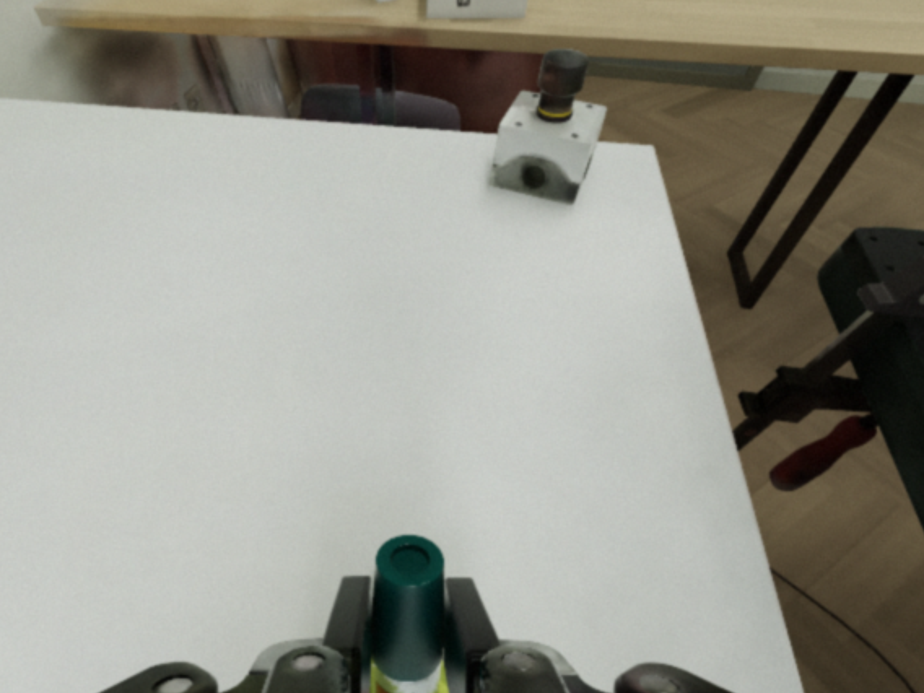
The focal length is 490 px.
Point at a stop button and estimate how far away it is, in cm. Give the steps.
Location: (529, 140)
Endpoints: (509, 110), (598, 137)
Span in pixels = sqrt((598 - 509)**2 + (137 - 110)**2) = 93 px
True span ~ 8.2 cm
Distance from the camera = focal length * true span / span in pixels = 490 * 8.2 / 93 = 43.2 cm
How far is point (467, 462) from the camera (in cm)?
30.6
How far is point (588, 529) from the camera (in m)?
0.282
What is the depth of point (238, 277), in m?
0.400
